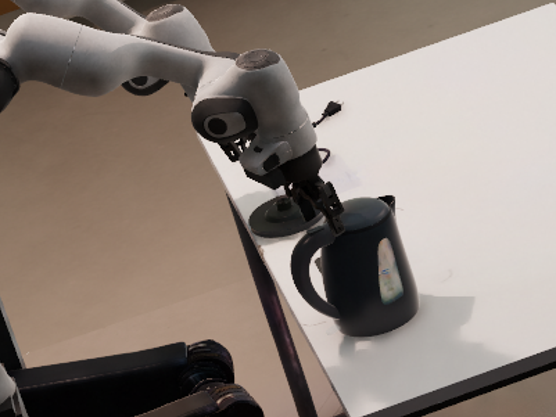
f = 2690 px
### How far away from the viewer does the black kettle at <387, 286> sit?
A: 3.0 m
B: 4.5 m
B

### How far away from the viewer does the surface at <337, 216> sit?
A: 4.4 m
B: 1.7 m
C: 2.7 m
A

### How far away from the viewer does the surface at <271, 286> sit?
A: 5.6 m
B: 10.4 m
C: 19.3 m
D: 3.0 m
A

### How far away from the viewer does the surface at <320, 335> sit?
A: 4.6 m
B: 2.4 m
A

